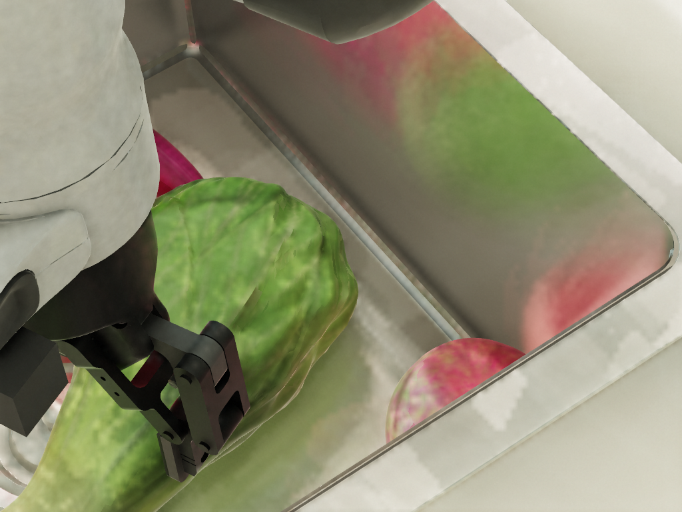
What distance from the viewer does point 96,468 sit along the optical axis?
2.611 feet

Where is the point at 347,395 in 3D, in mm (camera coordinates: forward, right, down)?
(878, 3, 65)

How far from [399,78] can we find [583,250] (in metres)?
0.125

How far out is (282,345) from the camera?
2.699 feet

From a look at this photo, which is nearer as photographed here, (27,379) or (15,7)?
(15,7)

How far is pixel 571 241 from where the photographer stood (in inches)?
29.55

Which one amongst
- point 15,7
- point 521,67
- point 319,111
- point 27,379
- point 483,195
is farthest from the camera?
point 319,111

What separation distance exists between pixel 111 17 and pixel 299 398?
1.098ft

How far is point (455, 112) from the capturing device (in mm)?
783

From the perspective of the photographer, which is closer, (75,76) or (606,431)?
(75,76)

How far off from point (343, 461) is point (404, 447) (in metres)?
0.231

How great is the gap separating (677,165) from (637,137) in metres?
0.020

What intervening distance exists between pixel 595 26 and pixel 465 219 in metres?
0.124

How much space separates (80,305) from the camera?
0.668 meters

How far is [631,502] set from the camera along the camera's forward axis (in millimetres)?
615

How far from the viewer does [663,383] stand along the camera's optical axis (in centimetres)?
64.1

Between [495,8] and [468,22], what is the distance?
0.013m

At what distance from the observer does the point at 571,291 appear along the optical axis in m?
0.774

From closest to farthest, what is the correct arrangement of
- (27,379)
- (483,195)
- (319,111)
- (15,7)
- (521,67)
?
1. (15,7)
2. (27,379)
3. (521,67)
4. (483,195)
5. (319,111)

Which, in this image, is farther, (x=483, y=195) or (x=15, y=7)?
(x=483, y=195)

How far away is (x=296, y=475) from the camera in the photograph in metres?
0.853

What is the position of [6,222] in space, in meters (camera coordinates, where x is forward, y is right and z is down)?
(0.611, -0.110, -0.011)

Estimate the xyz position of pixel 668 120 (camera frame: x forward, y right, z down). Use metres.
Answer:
(0.711, 0.125, -0.052)
